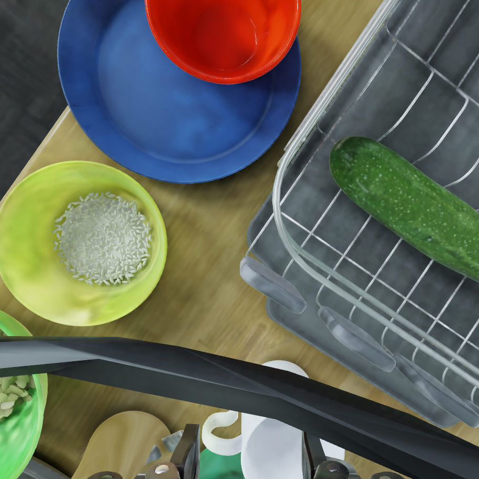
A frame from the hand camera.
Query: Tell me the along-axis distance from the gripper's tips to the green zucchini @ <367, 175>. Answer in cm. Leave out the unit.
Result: 3.0
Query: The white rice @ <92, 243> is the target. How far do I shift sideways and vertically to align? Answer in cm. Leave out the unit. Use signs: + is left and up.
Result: (13.5, 10.8)
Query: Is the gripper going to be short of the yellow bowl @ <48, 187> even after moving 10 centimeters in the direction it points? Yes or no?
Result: No.
